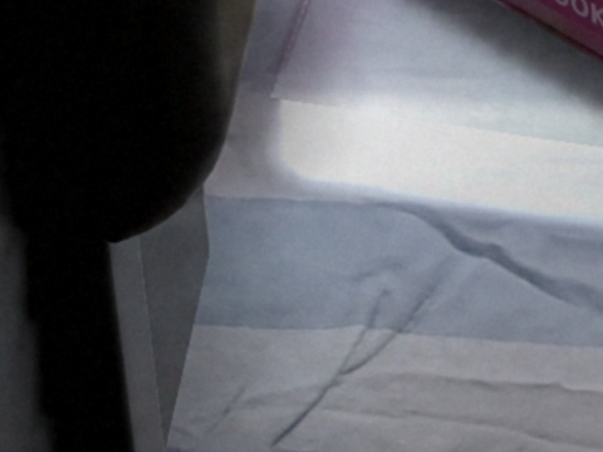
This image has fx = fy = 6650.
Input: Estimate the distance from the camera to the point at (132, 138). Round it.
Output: approx. 1.8 m
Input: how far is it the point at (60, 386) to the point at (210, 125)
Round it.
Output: approx. 0.1 m
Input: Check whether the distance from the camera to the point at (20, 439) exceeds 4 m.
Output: no
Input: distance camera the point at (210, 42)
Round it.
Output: approx. 1.8 m
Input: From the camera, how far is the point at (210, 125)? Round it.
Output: approx. 1.9 m
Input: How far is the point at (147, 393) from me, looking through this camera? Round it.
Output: approx. 1.9 m
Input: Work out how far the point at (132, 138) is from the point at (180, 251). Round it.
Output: approx. 0.2 m
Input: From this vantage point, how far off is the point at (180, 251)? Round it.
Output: approx. 2.0 m
